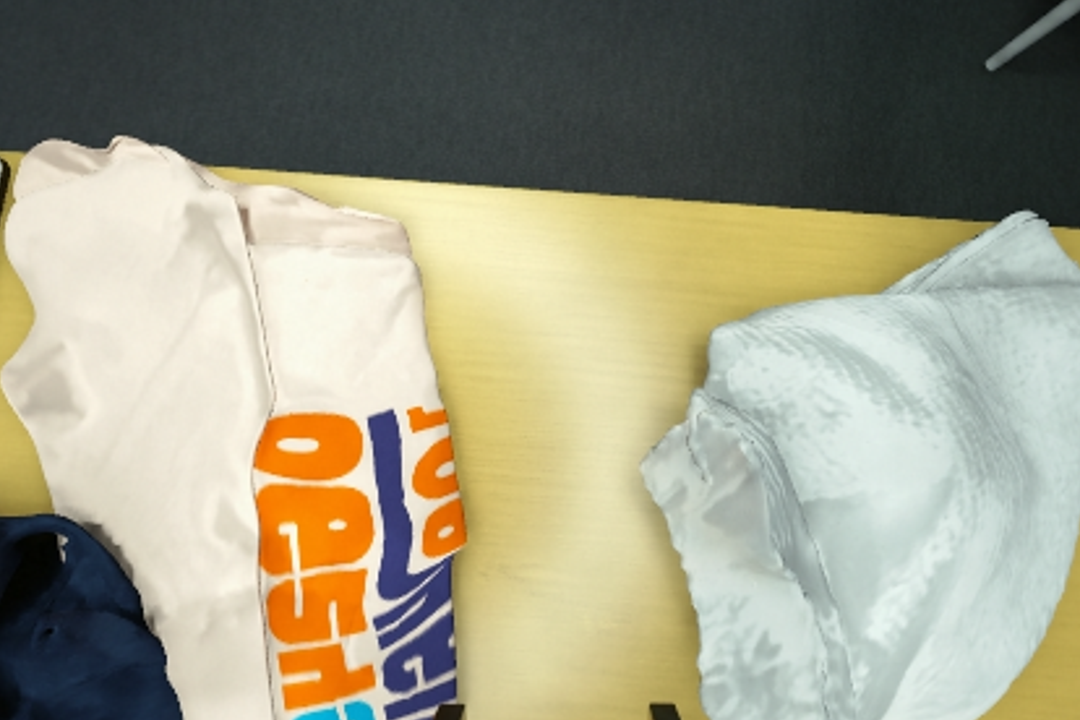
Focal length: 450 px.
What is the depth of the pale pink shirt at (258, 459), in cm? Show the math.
Physical span ≈ 19.9 cm
Endpoints: (52, 499), (448, 424)
Span in the image = √((448 - 52)² + (499 - 424)²) = 403 px
Depth = focal length · physical span / span in the image = 450 · 19.9 / 403 = 22.2 cm
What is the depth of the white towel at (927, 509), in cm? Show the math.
Physical span ≈ 19.6 cm
Endpoints: (846, 294), (999, 698)
Span in the image = √((999 - 846)² + (698 - 294)²) = 432 px
Depth = focal length · physical span / span in the image = 450 · 19.6 / 432 = 20.4 cm
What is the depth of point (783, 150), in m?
1.028
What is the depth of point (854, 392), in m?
0.194
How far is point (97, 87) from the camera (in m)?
1.022
